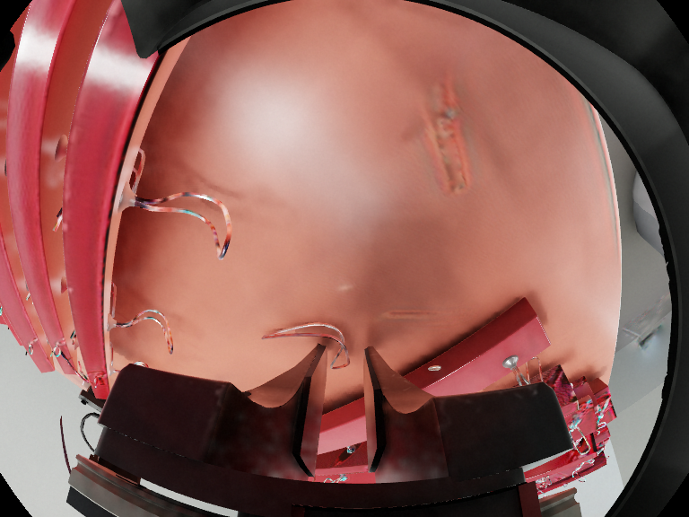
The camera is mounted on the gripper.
distance camera the red bar near [509, 346]
(in cm)
Answer:
about 12.1 cm
Is it the spot at [410, 374] or the spot at [126, 194] that's closer to the camera?
Answer:
the spot at [126, 194]
Between the spot at [282, 332] and the spot at [410, 374], how far is it? (in cm)
Answer:
about 7.8 cm
How far from the camera would you say the hook near [274, 334] is? (in cm)
Answer:
about 13.9 cm
From this vantage point, how far off is the spot at [102, 364]? (in cm)
Answer:
about 10.6 cm
How far back from the lens is the spot at [282, 332]? (in cm)
Answer:
about 13.8 cm
Let me know the depth of the spot at [164, 56]. (in cm)
Answer:
about 3.3 cm
Find the depth of the spot at [505, 363]. (in cm)
Answer:
about 12.7 cm
